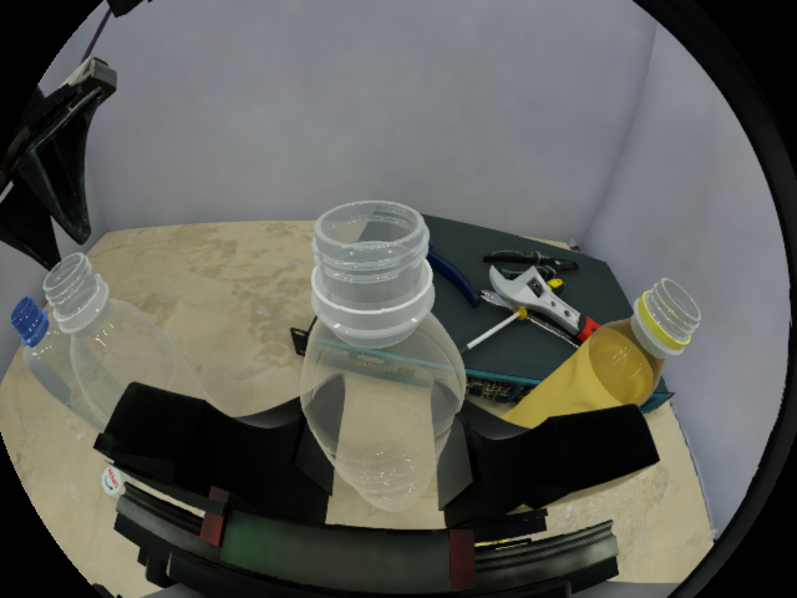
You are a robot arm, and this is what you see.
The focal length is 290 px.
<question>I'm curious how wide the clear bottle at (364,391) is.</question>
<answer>0.048 meters.</answer>
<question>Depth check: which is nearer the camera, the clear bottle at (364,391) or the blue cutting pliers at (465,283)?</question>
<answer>The clear bottle.</answer>
